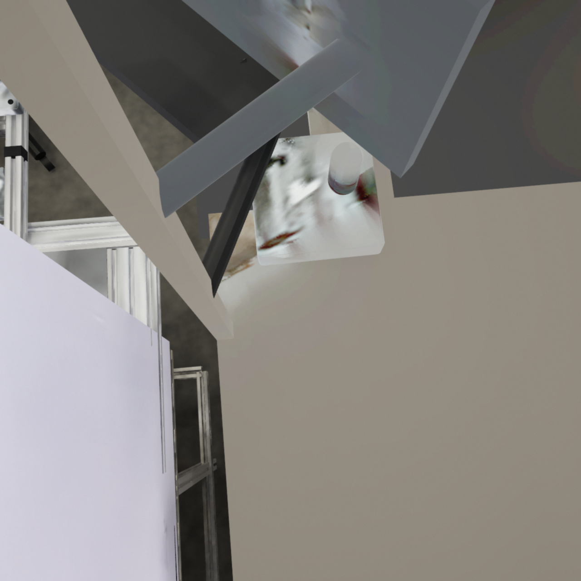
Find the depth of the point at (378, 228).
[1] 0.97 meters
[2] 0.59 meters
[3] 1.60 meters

[1]

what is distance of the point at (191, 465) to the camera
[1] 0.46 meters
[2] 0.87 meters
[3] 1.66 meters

[3]

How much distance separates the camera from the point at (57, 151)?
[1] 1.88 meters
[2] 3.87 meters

[1]

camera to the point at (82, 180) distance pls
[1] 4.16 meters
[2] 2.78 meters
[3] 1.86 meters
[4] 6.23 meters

[3]

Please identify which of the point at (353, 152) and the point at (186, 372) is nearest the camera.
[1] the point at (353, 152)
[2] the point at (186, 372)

[1]

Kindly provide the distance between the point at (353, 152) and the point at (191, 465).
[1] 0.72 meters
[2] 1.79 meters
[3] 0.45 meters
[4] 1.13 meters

[4]

